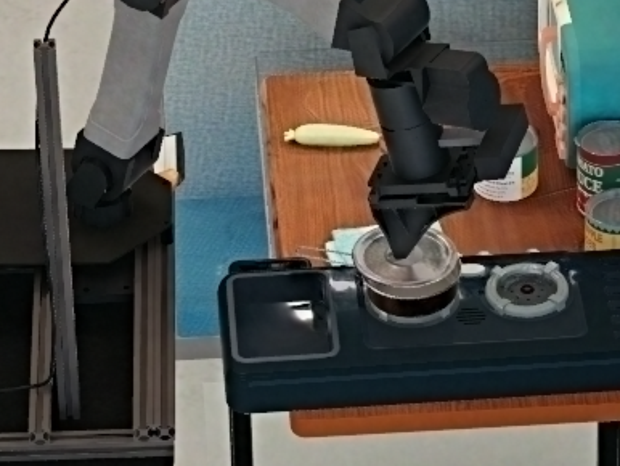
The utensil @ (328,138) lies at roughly 4.8 m from the camera.
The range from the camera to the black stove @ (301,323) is 4.6 m.
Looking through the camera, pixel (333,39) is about 4.4 m away.
